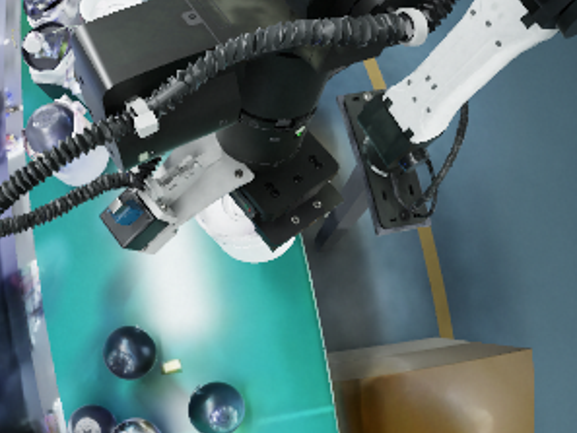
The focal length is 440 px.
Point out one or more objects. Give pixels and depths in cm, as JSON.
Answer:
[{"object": "black dome", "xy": [224, 414], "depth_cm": 49.5}]

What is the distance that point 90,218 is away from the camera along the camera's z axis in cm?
59.4

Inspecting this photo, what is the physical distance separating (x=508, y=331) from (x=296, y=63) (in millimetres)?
1420

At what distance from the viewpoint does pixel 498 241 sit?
4.584 ft

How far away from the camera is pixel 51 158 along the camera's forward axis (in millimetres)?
141

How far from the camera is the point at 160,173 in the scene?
27.9 cm

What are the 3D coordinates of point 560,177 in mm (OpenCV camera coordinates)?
(1022, -190, 1468)

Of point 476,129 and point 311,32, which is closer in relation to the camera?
point 311,32

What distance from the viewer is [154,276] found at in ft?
1.902

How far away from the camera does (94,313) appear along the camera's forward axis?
1.850 feet

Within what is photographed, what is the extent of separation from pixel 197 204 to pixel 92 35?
0.457 ft

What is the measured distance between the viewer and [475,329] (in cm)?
132.9

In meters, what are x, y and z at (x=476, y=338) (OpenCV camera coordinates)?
(0.624, 0.363, 1.323)

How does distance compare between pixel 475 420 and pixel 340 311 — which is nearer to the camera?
pixel 475 420

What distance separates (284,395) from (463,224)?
1.053 metres

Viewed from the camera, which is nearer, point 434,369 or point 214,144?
point 214,144

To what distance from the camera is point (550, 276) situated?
1.383 meters

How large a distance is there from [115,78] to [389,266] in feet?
4.213
